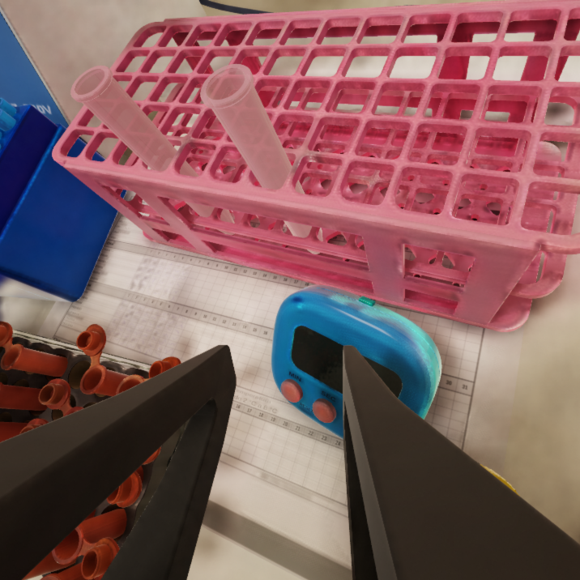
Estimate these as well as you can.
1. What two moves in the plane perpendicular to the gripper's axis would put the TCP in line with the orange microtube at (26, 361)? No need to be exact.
Left: 14 centimeters, down: 4 centimeters.
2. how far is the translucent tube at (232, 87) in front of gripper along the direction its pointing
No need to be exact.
About 5 centimeters.
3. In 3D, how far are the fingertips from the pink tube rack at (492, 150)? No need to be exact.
About 17 centimeters.
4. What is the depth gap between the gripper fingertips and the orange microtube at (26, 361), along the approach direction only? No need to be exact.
About 5 centimeters.
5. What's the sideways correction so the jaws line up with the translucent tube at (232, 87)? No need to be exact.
Left: 2 centimeters.
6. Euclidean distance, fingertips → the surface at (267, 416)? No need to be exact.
About 8 centimeters.
